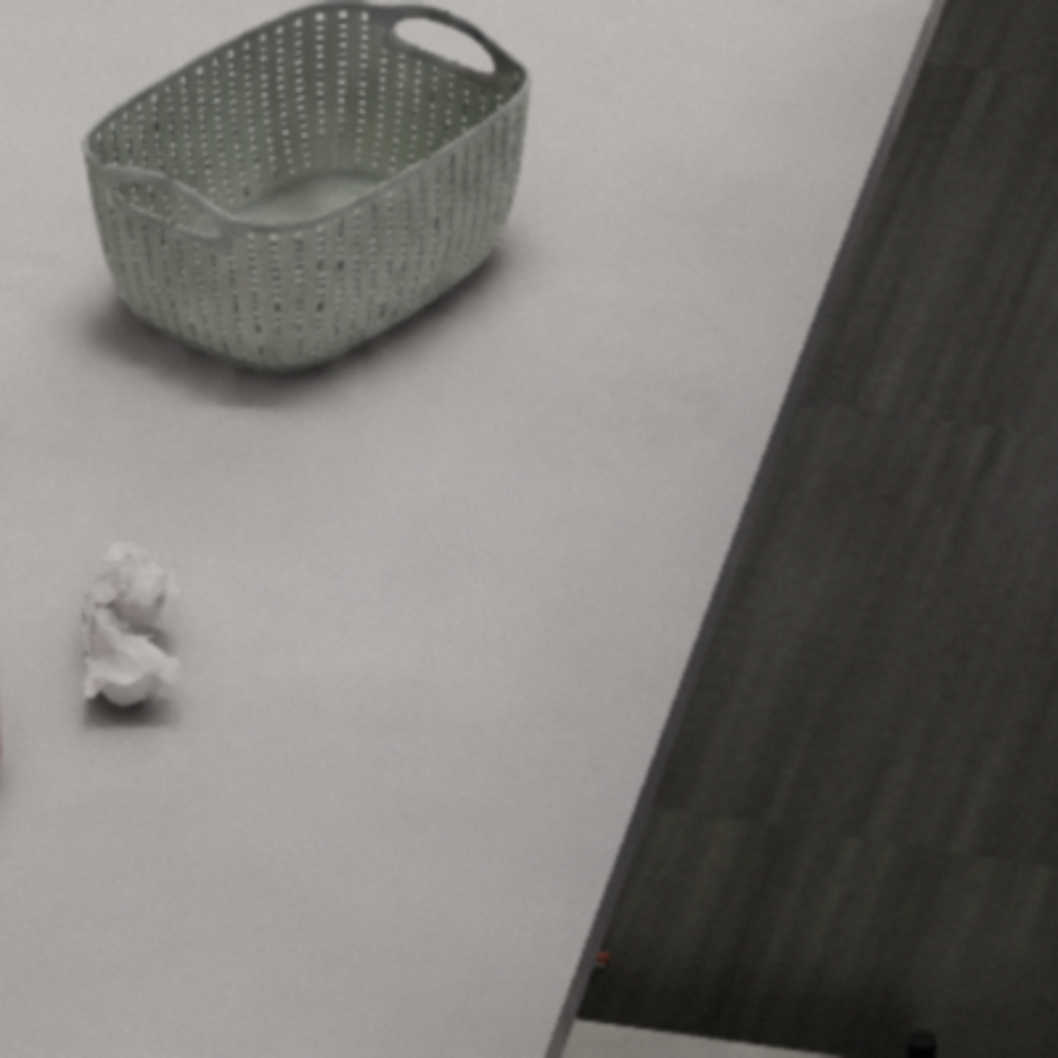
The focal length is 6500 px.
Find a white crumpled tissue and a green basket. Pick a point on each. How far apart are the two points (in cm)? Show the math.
White crumpled tissue: pixel (120, 601), depth ≈ 294.5 cm
Green basket: pixel (273, 276), depth ≈ 310.7 cm
Offset across the image ≈ 16.9 cm
Depth offset = 310.7 - 294.5 = 16.2 cm
Straight-line distance = √(offset across the image² + depth offset²) = √(16.9² + 16.2²) = 23.4 cm
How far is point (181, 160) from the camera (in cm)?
324.2
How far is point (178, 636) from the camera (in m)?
2.966
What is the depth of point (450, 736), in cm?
289.3
